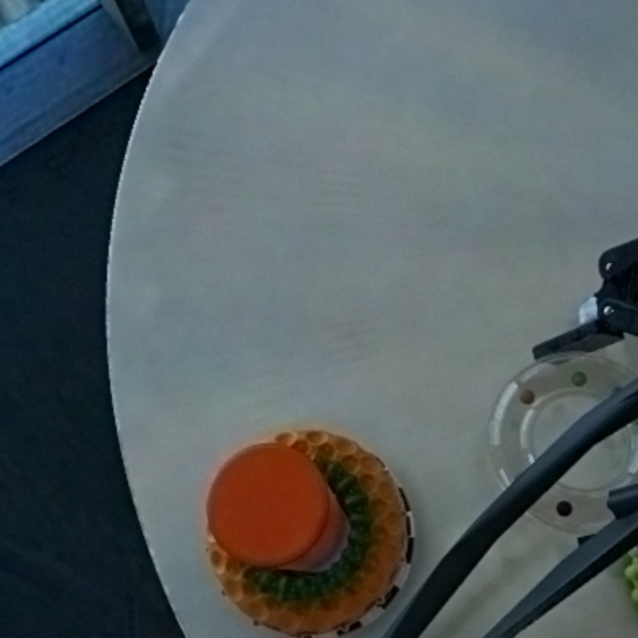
From the lens, the dark green ring seen at (x=323, y=585) is about 0.314 m away.
As the crow flies, the dark green ring seen at (x=323, y=585) to the surface at (x=450, y=15) is 0.395 m.
In this image, the depth of the surface at (x=455, y=88) is roughly 0.515 m.
